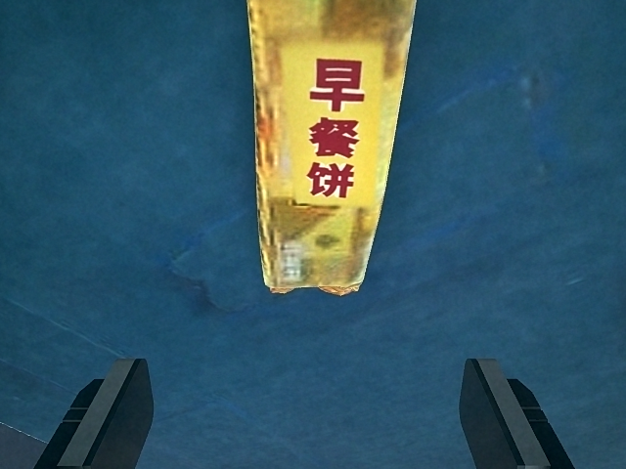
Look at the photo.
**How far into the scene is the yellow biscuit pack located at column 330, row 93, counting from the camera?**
about 19.5 cm

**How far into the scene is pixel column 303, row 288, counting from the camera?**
about 34.4 cm

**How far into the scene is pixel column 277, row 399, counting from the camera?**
about 45.0 cm

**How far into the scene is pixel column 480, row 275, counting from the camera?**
about 33.9 cm

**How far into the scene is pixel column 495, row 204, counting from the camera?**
about 29.6 cm

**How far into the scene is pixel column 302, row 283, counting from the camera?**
about 27.5 cm

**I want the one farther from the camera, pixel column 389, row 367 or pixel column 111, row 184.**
pixel column 389, row 367

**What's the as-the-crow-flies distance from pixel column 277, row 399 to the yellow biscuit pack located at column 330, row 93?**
about 32.3 cm

